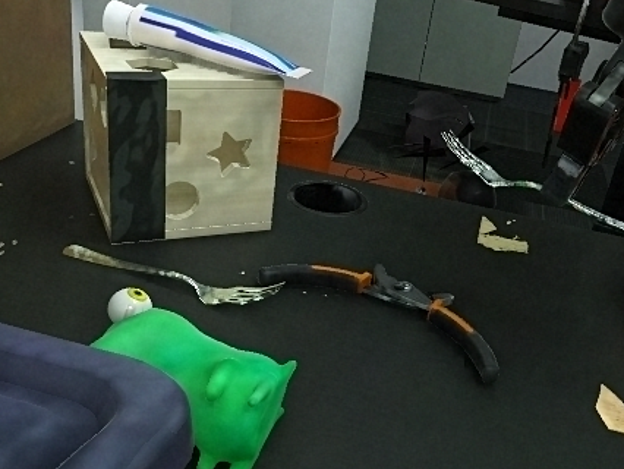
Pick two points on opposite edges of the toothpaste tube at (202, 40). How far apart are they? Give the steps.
True span ≈ 13.8 cm
Edge pixels: (127, 22), (292, 63)
Span in the image = √((292 − 127)² + (63 − 22)²) = 170 px
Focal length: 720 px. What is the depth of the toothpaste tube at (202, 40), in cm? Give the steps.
Depth = focal length × true span ÷ span in the image = 720 × 13.8 ÷ 170 = 58.4 cm
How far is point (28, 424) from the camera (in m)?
0.210
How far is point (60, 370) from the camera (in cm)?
23.2
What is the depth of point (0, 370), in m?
0.237
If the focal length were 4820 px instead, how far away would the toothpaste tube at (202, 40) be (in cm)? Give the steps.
Depth = focal length × true span ÷ span in the image = 4820 × 13.8 ÷ 170 = 391.3 cm
